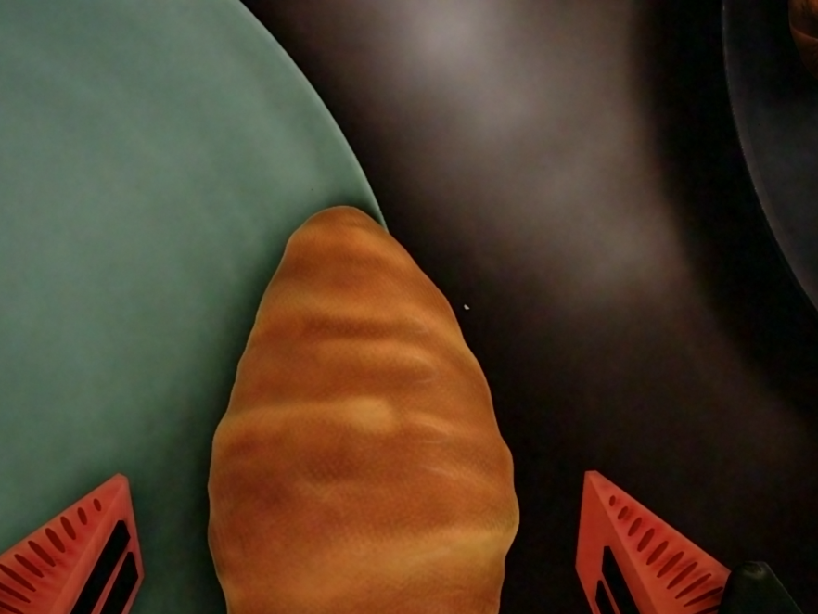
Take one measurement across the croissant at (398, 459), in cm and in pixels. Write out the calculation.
Real span ≈ 6.7 cm
Opposite edges: (211, 459), (512, 459)
Span in the image = 512 - 211 = 301 px
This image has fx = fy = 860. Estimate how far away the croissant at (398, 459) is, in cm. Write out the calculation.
Depth = focal length * real span / span in the image = 860 * 6.7 / 301 = 19.1 cm
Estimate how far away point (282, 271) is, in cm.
21.0
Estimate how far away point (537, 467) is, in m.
0.269
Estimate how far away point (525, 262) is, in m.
0.278
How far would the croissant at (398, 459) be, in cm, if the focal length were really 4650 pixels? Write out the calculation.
Depth = focal length * real span / span in the image = 4650 * 6.7 / 301 = 103.5 cm
